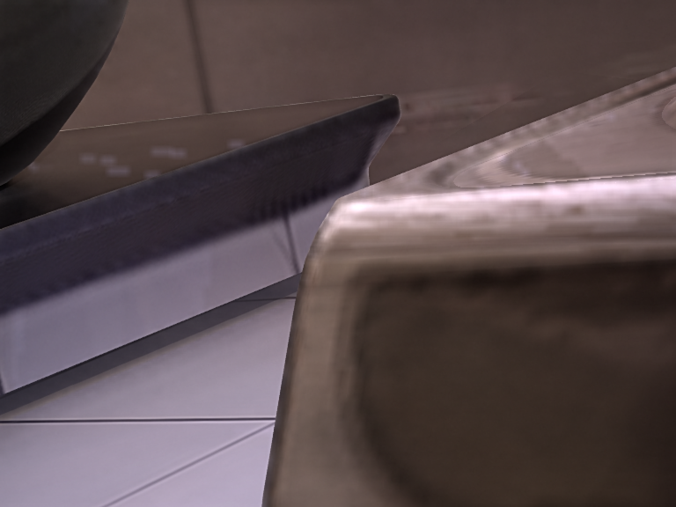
the camera and the spot at pixel (513, 400) more than 80 centimeters apart? Yes or no?
Answer: No.
Which lies at a shorter distance from the camera: the spot at pixel (663, 193) or the spot at pixel (515, 164)?
Answer: spot at pixel (663, 193)
In this picture, how far from the camera is the spot at pixel (584, 483), in centimeters? Digits only.
Answer: 46.7
Give me the depth of the spot at pixel (156, 31). (Unit: centimeters) Digits only.
Answer: 111.4
What's the depth of the spot at pixel (470, 50) in this frame, in centimeters? Digits only.
Answer: 100.9
What depth would a depth sensor at the camera report for the spot at pixel (4, 290), in centimeters? Digits only.
Answer: 79.7
dist the spot at pixel (515, 164) to the spot at pixel (470, 50), in centimeters? Digits only.
Answer: 45.6
